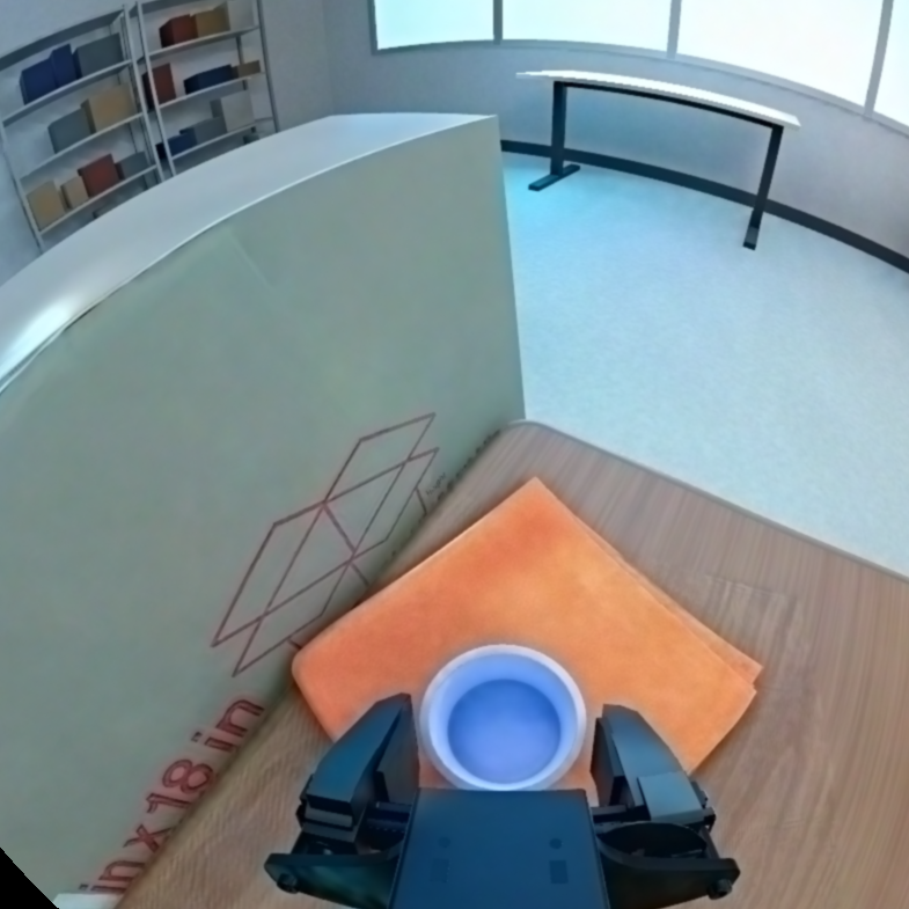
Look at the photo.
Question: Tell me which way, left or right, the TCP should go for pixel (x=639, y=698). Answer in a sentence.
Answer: From the hand's current position, pixel (x=639, y=698) is to the right.

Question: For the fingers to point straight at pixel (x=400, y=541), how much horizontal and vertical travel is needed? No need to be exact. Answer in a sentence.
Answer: Before approaching pixel (x=400, y=541), the arm must first move 5 centimeters left and 3 centimeters up.

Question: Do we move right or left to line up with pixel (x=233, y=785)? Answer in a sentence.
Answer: From the hand's current position, pixel (x=233, y=785) is to the left.

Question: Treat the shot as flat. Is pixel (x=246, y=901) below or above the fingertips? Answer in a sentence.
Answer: In the shot, pixel (x=246, y=901) is below the fingertips.

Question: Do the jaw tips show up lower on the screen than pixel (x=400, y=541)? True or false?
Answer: True.

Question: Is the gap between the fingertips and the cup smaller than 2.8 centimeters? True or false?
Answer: False

